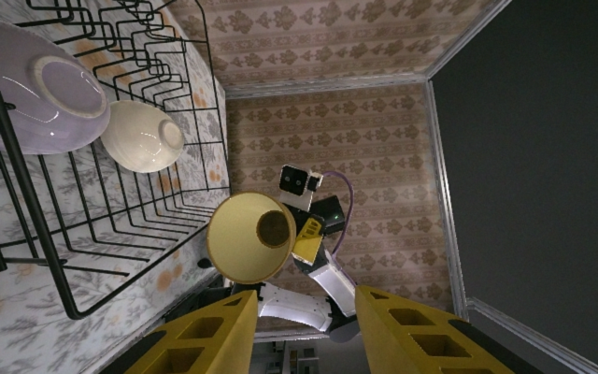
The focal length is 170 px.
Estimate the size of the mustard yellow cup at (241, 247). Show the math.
True span: about 7.4 cm
Edge pixels: (223, 275), (275, 198)
Span in the image = sqrt((275 - 223)^2 + (275 - 198)^2) = 93 px
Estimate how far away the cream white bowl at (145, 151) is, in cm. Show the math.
True span: about 10.7 cm
Edge pixels: (132, 170), (152, 105)
Span in the image = sqrt((152 - 132)^2 + (170 - 105)^2) = 68 px
Distance = focal length * true span / span in the image = 170 * 10.7 / 68 = 26.7 cm
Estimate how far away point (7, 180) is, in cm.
16.1
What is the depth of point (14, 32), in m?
0.14
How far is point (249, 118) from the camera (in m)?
0.82
